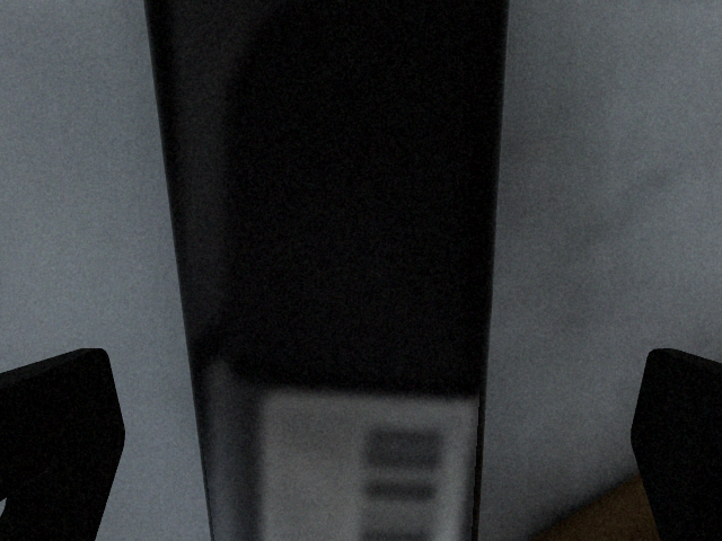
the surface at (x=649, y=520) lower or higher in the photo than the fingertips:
Lower
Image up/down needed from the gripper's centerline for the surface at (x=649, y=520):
Down
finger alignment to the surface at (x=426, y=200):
Right by 0.006m; up by 0.022m
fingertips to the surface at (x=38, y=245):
0.094m
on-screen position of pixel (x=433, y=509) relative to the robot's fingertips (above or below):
Below
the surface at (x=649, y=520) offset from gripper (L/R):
Right by 0.061m
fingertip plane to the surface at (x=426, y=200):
0.010m
